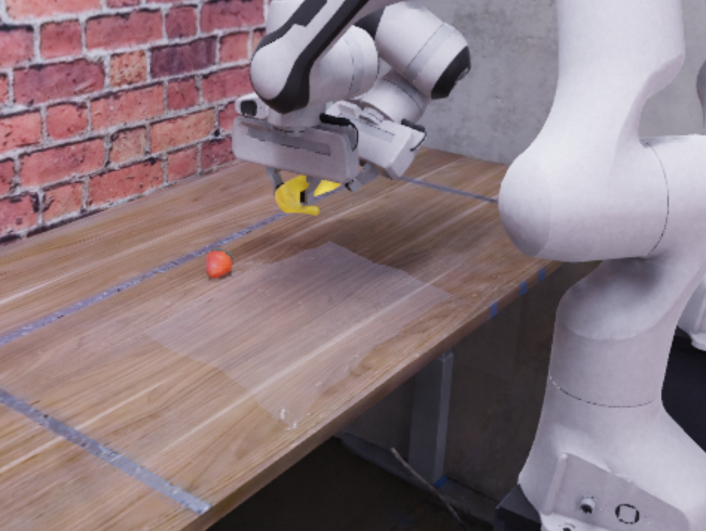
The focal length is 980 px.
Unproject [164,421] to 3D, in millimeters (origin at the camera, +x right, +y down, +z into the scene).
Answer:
(-224, 185, 1153)

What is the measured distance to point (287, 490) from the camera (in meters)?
2.457

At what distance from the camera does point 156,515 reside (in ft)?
3.268

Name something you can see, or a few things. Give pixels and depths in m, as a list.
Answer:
- translucent sheet (292, 339): 1.349 m
- yellow banana (292, 201): 1.382 m

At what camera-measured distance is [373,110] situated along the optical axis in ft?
4.856

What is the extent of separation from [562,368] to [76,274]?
2.790ft

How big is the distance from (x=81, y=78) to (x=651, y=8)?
108.9 cm

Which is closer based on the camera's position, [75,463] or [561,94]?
[561,94]

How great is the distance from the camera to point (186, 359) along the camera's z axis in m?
1.292

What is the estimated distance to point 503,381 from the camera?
2305 millimetres

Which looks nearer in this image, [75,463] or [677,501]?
[677,501]

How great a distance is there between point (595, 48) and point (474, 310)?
2.119 feet

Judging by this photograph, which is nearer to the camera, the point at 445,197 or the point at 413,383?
the point at 445,197

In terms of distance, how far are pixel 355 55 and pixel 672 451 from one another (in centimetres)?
61.8

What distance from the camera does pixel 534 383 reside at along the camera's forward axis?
2.257 meters

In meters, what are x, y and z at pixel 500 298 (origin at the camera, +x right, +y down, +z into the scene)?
(0.225, 0.050, 1.508)

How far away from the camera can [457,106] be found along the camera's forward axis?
216.0 cm

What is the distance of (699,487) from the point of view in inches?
37.57
